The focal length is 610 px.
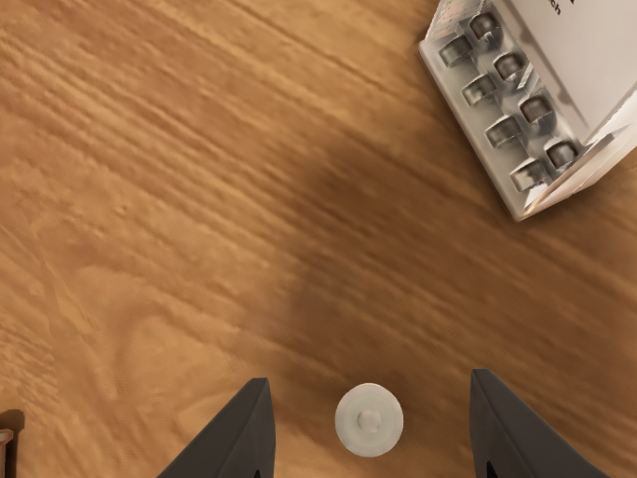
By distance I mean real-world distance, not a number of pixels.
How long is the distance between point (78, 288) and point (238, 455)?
124 millimetres

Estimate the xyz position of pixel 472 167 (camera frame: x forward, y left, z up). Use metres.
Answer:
(0.189, -0.049, 0.023)

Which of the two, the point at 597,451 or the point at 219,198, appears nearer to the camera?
the point at 597,451

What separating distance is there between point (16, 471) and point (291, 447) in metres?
0.077

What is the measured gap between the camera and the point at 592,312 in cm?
17.6

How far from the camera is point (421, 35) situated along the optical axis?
200 millimetres

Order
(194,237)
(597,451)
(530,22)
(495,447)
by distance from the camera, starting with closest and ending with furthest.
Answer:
(495,447), (530,22), (597,451), (194,237)

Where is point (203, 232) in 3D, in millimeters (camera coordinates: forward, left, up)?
(191, 35, 2)

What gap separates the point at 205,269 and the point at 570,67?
12.0 cm

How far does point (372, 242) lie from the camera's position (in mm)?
186

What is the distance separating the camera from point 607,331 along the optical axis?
6.88 inches

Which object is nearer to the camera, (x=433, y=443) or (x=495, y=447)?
(x=495, y=447)

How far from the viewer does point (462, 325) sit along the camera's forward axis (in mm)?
179

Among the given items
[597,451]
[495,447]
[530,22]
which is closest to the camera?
[495,447]

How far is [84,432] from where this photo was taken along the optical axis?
0.594 feet

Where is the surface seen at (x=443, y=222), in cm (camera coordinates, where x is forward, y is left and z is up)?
(18.6, -3.9, 0.5)

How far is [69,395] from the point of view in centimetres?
18.4

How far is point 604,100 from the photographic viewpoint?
4.21 inches

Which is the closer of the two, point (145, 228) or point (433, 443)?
point (433, 443)

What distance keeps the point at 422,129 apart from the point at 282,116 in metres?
0.046

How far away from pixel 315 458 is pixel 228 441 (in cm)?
9.8

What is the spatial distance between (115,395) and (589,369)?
0.137 metres

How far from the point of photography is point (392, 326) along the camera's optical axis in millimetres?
180
